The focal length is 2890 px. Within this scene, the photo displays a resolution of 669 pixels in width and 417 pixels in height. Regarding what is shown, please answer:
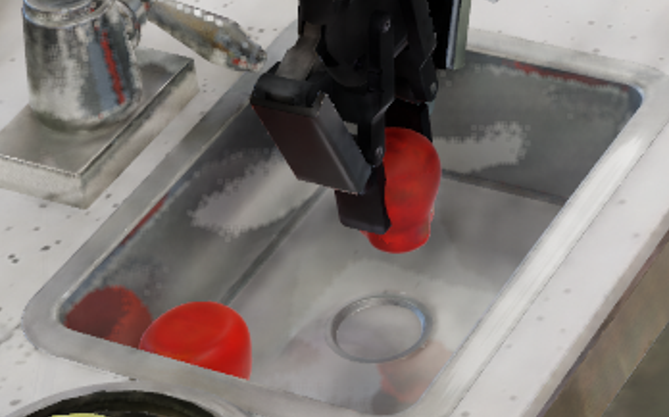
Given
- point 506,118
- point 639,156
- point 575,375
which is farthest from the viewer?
point 506,118

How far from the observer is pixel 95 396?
1061mm

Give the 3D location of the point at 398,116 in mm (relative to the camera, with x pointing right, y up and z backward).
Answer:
(26, 38, -1183)

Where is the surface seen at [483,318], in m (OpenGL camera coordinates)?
(0.057, -0.042, -1.095)

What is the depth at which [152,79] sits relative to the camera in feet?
4.012

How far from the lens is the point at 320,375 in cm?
118.4

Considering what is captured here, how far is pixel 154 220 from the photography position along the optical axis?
1181mm

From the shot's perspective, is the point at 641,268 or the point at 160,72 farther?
the point at 160,72

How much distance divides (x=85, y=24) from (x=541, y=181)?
0.719ft

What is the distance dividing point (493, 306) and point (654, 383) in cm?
25.6

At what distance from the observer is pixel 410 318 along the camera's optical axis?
1.211 m

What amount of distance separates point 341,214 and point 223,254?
0.236 ft

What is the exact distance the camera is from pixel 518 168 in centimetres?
126.0

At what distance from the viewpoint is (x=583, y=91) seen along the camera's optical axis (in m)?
1.220

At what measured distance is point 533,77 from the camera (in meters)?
1.231

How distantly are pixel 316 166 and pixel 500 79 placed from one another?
147mm

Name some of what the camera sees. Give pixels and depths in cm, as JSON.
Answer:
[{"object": "tap lever", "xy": [227, 39], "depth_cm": 121.4}, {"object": "red toy", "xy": [410, 183], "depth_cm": 116.2}]

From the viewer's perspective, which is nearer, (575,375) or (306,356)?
(575,375)
